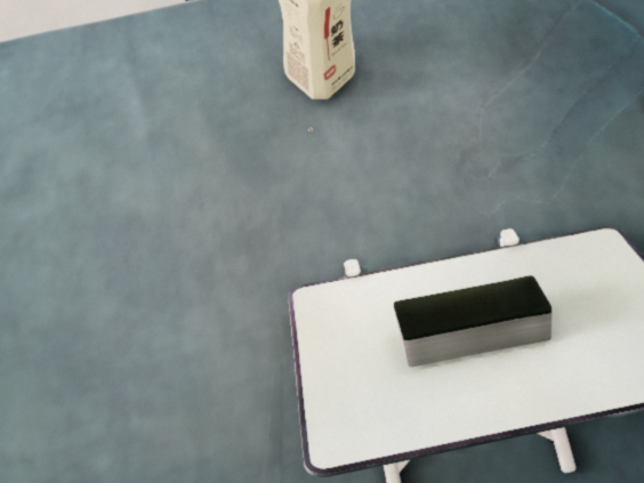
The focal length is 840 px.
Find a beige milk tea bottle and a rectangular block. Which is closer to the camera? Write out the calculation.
Beige milk tea bottle: at (327, 59), depth ≈ 78.3 cm
Rectangular block: at (448, 319), depth ≈ 61.6 cm
Depths: 61.6 < 78.3
Closer to the camera: rectangular block
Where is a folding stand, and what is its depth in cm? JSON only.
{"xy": [563, 447], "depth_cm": 69.6}
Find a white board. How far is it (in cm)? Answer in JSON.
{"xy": [401, 408], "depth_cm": 58.3}
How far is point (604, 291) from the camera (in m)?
0.67
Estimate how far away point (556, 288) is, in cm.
68.5
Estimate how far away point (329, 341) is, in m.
0.66
